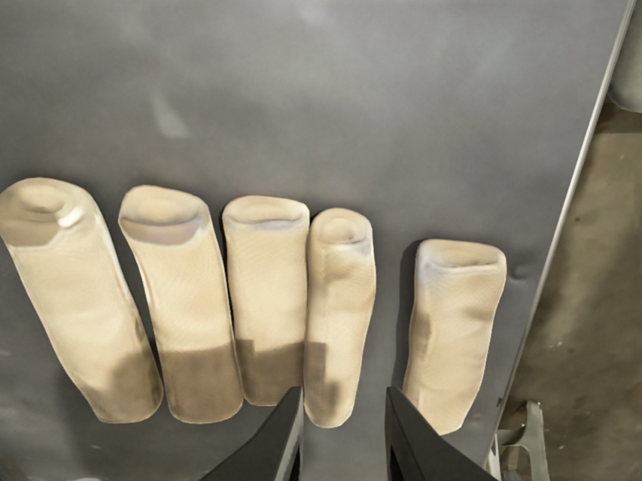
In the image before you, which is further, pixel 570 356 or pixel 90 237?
pixel 570 356

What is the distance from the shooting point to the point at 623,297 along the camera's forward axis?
1.11 metres

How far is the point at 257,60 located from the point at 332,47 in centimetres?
2.1

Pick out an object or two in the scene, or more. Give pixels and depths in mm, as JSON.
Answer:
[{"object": "beige cylindrical roll", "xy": [460, 337], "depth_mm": 216}]

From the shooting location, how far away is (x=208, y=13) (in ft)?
0.53

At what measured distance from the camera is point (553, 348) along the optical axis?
121.3cm

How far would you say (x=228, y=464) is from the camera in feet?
0.36

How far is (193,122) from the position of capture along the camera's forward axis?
0.595ft

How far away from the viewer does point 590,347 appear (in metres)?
1.21

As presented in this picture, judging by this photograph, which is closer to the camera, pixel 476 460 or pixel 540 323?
pixel 476 460

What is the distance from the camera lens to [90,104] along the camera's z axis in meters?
0.18

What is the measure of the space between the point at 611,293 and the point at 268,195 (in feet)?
3.51

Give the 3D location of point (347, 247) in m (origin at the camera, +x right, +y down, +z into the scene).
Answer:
(0.008, 0.002, 0.187)

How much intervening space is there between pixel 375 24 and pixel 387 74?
0.01 m

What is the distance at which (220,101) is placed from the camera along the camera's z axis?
177 millimetres

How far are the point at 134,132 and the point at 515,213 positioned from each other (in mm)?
123

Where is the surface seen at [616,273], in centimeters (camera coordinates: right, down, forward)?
(52.4, 5.8, 107.4)

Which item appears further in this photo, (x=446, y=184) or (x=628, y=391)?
(x=628, y=391)
